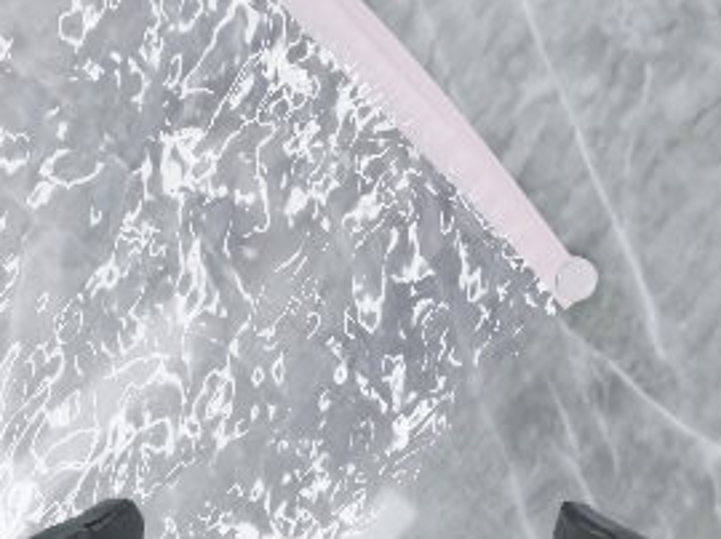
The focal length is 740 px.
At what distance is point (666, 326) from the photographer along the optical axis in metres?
0.302

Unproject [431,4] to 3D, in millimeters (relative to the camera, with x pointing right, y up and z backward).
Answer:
(29, 100, -304)

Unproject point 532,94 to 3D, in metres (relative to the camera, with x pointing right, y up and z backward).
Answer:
(0.070, 0.067, -0.305)

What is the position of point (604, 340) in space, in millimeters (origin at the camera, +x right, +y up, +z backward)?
(102, -30, -299)

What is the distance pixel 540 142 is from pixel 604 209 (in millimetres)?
38

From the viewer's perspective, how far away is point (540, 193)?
302mm

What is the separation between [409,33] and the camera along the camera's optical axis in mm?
302

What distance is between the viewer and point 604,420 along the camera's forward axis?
0.296 m

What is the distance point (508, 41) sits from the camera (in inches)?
12.05

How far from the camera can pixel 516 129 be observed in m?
0.303

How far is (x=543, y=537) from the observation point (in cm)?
28.9

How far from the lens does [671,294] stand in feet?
0.996

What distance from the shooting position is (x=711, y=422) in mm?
300
